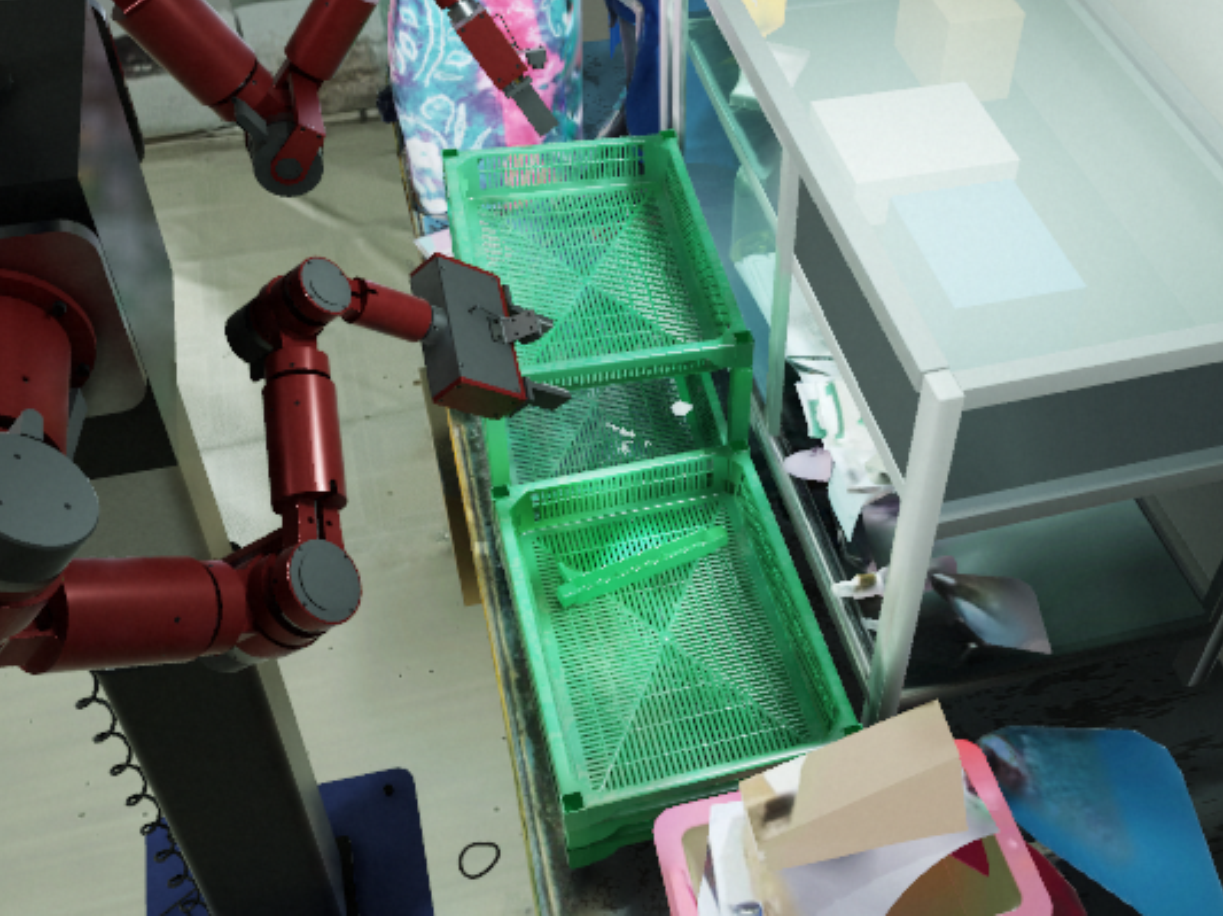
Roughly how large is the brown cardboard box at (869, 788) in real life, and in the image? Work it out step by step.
Physical size ≈ 19.6 cm
Edge pixels: (748, 823), (961, 762)
Size in the image = √((961 − 748)² + (823 − 762)²) = 222 px
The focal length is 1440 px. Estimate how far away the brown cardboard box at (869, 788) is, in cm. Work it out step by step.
Depth = focal length × physical size ÷ size in the image = 1440 × 19.6 ÷ 222 = 127.1 cm
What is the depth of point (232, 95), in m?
1.664
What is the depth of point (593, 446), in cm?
179.6
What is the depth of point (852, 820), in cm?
122.1
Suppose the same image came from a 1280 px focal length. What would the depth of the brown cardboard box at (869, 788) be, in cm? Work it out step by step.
Depth = focal length × physical size ÷ size in the image = 1280 × 19.6 ÷ 222 = 113.0 cm
